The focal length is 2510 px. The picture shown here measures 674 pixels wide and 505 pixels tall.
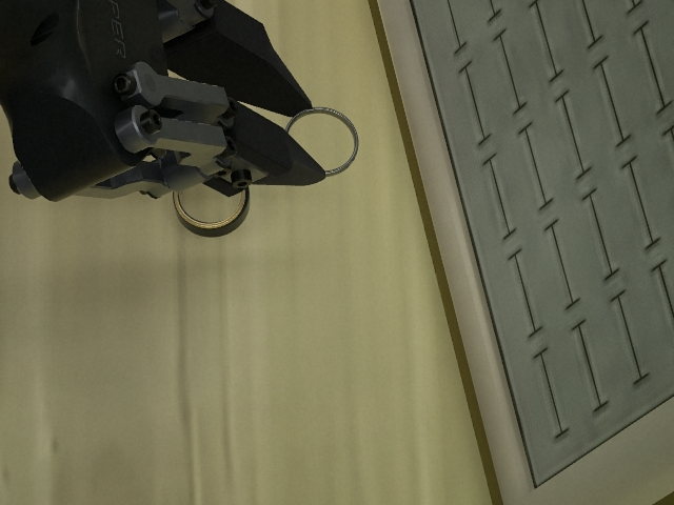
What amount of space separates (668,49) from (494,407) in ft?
0.391

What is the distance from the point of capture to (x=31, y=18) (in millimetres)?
564

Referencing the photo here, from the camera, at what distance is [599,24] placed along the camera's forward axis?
0.687 m

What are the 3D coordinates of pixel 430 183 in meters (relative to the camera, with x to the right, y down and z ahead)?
(0.028, -0.021, 0.746)

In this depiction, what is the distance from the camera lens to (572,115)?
2.285ft

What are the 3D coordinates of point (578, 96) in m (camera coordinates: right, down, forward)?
(0.067, -0.043, 0.694)

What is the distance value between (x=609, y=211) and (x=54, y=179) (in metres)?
0.170

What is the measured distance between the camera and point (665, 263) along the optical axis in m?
0.660

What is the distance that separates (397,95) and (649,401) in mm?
154

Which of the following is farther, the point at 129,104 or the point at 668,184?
the point at 668,184

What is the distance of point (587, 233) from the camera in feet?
2.261

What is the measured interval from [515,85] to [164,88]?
0.155 metres

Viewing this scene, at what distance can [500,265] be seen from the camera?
723 millimetres

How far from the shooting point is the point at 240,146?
639 mm

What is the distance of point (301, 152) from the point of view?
67.3 cm

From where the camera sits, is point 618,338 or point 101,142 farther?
point 618,338

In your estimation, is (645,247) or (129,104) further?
(645,247)
